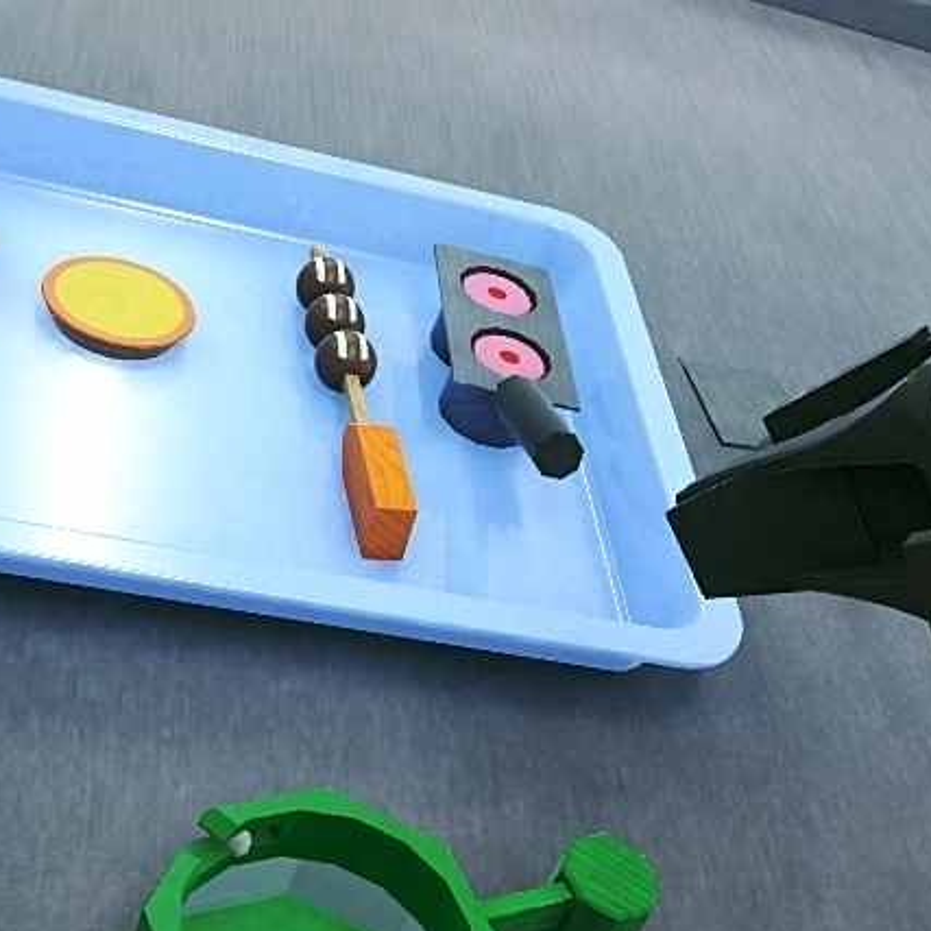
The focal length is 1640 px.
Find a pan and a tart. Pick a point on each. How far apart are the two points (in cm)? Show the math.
Pan: at (472, 397), depth ≈ 59.3 cm
Tart: at (127, 306), depth ≈ 58.0 cm
Gap in the image plane ≈ 12.6 cm
Depth gap = 59.3 - 58.0 = 1.3 cm
Distance = √(gap in the image plane² + depth gap²) = √(12.6² + 1.3²) = 12.7 cm
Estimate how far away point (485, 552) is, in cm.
55.7
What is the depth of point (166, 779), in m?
0.445
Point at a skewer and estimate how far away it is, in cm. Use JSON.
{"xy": [369, 463], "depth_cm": 53.6}
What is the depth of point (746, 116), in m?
0.924
